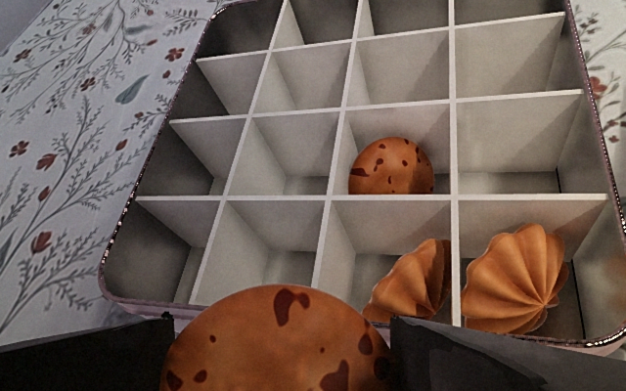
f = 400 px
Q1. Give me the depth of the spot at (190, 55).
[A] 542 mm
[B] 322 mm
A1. [B]

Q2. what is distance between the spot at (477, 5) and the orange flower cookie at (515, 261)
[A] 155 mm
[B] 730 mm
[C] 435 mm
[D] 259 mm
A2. [A]

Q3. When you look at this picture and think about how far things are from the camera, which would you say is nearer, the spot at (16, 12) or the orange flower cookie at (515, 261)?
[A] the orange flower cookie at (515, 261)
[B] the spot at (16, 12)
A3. [A]

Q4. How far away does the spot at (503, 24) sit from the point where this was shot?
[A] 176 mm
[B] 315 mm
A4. [A]

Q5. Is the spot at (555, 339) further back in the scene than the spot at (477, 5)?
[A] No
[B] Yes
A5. [A]

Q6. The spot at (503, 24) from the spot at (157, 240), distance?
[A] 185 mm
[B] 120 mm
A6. [A]

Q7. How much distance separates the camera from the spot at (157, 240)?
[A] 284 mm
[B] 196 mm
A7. [B]

